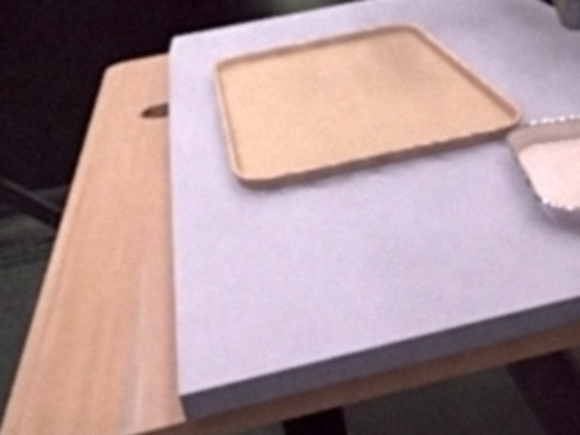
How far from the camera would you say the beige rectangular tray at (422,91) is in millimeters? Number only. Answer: 794
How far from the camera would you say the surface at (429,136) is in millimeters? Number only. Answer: 694
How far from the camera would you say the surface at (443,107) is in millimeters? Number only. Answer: 748
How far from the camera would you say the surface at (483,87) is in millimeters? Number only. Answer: 755
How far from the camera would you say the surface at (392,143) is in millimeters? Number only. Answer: 694
